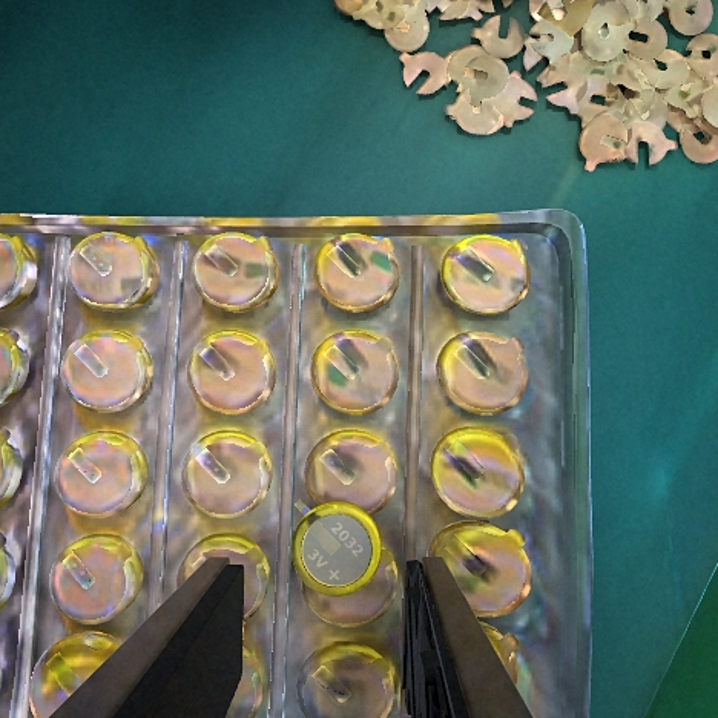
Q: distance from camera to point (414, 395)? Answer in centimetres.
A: 10.8 centimetres.
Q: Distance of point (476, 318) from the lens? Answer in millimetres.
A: 110 millimetres.
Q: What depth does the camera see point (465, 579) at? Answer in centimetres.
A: 10.1 centimetres.
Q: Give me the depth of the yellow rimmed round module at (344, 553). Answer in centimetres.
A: 10.0 centimetres.
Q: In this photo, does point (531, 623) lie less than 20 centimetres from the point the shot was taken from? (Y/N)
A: Y.
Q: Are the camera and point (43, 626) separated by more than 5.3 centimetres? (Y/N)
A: Y.
